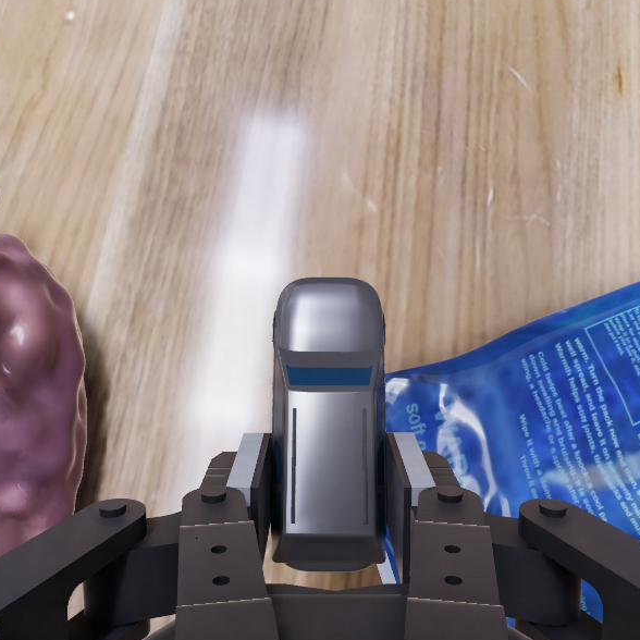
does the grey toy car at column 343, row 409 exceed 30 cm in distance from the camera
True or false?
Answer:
false
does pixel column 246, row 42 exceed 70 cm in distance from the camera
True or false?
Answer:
false
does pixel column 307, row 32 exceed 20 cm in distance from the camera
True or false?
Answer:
true
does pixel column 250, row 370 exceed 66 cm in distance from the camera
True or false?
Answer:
false
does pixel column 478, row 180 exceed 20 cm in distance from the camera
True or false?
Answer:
true
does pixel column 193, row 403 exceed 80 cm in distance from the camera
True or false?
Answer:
false
